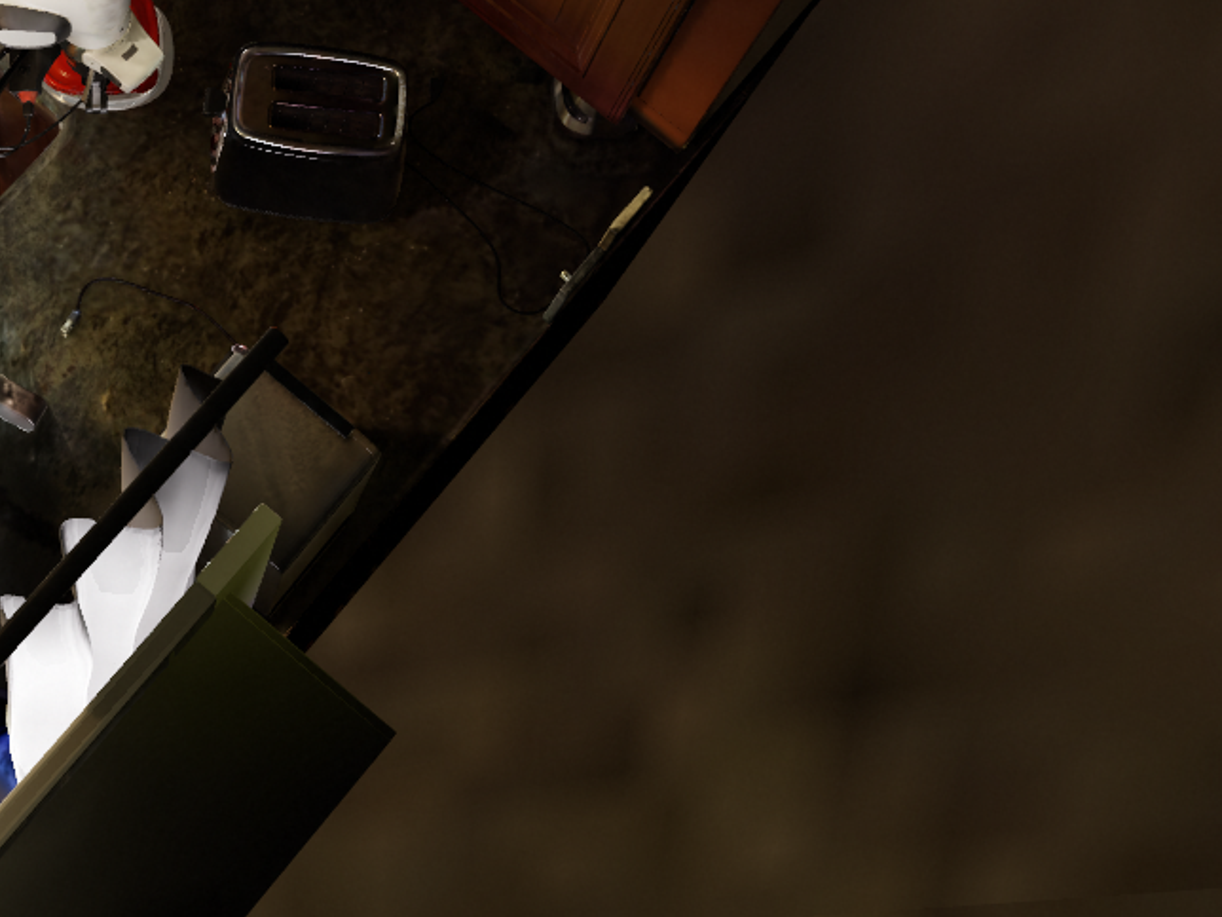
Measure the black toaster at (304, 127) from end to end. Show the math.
Actual size ≈ 23.4 cm
Edge pixels: (295, 218), (313, 45)
Size in pixels = √((313 − 295)² + (218 − 45)²) = 174 px
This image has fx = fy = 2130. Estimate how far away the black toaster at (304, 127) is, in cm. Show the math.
Distance from the camera = focal length × actual size / size in pixels = 2130 × 23.4 / 174 = 286.4 cm
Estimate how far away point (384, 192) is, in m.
2.714
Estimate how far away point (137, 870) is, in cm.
139.1
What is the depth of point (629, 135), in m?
2.857
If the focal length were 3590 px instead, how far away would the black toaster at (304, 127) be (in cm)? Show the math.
Distance from the camera = focal length × actual size / size in pixels = 3590 × 23.4 / 174 = 482.8 cm
